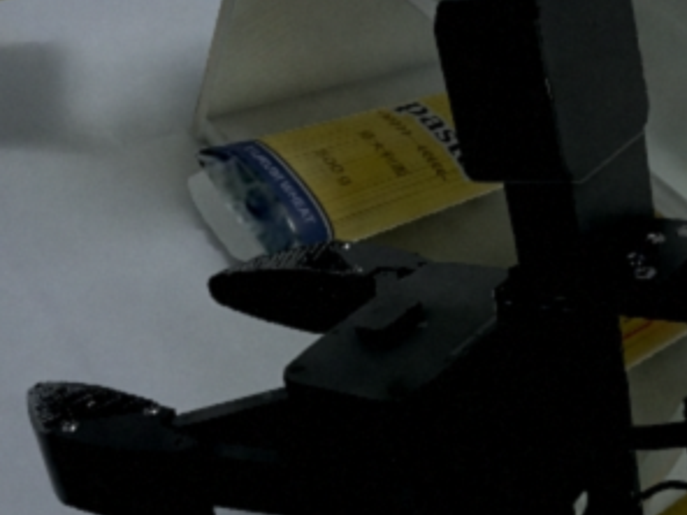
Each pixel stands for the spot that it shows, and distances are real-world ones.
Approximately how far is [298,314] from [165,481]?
117 millimetres

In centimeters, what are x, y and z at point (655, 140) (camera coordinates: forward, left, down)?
(48.8, -12.6, -4.7)

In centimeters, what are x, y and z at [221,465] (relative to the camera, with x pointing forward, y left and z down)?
(34.5, 3.4, 5.7)

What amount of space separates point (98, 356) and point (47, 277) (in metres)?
0.054

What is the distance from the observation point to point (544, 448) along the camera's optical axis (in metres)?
0.314

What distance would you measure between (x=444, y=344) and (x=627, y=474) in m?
0.066

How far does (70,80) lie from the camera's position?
0.711m

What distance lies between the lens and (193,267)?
0.624 meters

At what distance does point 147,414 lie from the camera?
366 millimetres

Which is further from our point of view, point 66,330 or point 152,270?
point 152,270

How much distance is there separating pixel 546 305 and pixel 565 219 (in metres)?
0.024

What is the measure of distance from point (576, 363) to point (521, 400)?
3.1 cm

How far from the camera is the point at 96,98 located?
2.311ft

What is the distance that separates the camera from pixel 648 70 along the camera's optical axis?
52.8 cm

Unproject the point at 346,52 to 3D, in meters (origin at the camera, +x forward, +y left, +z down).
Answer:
(0.732, -0.002, -0.123)

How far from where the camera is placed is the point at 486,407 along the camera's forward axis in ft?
1.038

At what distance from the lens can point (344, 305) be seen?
0.439 meters

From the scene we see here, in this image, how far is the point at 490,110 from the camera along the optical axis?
0.908 feet

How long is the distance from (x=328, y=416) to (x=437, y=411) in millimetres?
30
